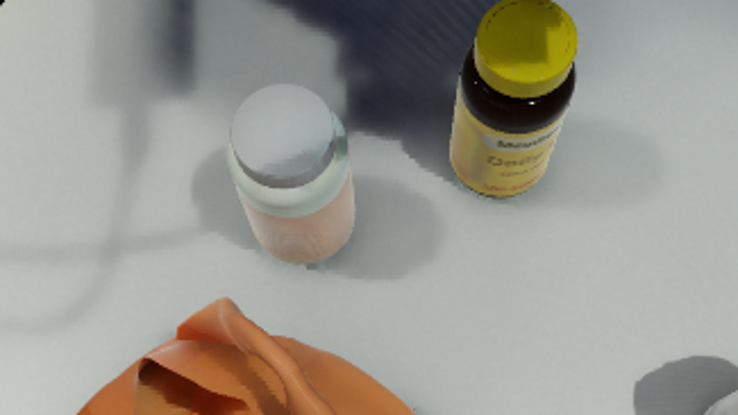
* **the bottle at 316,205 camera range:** 15.2 inches
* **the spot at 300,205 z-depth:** 15.0 inches
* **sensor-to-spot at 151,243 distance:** 18.1 inches
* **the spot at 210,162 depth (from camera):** 18.7 inches
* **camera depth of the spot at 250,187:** 14.9 inches
